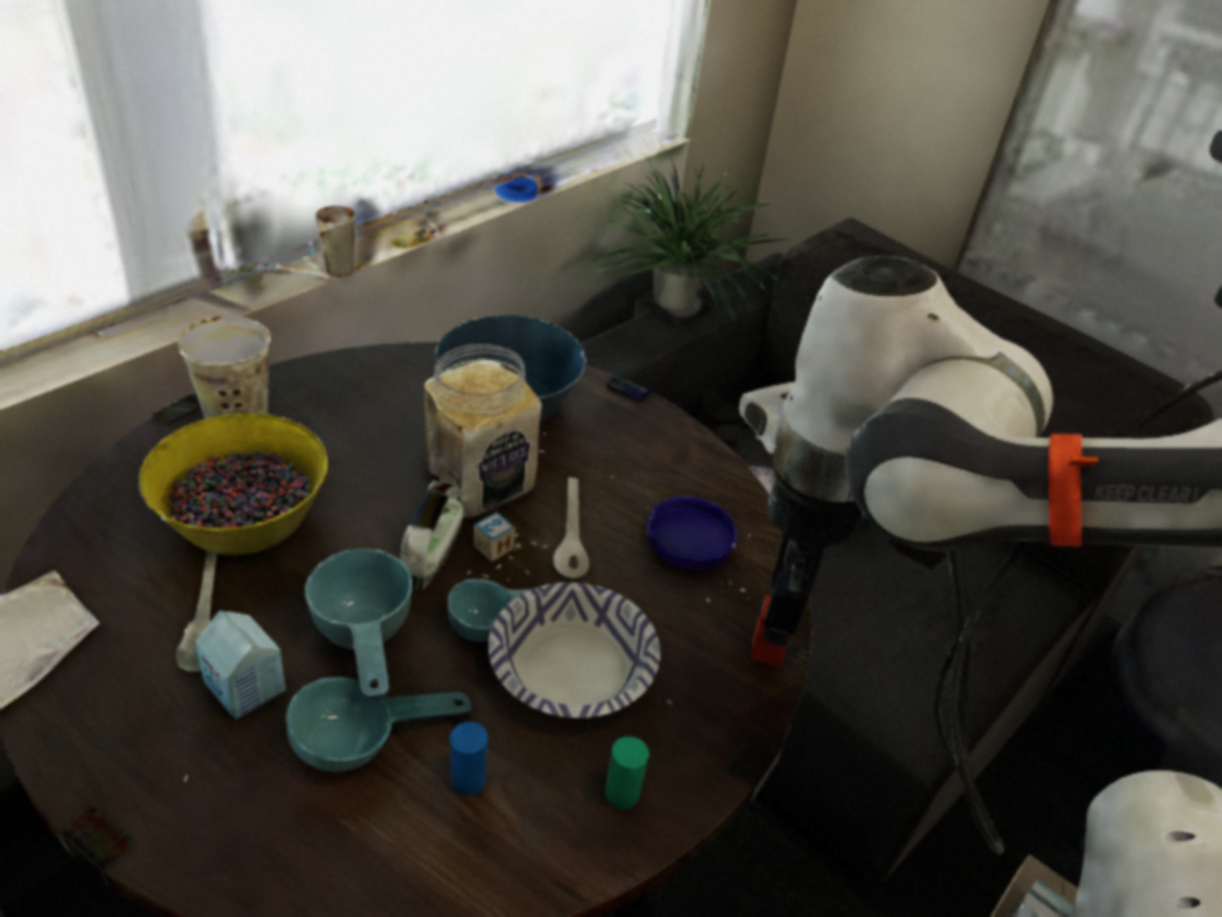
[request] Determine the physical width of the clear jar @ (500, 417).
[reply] 5.0 inches
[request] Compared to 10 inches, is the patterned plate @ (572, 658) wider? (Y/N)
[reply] N
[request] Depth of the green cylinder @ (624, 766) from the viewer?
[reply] 30.9 inches
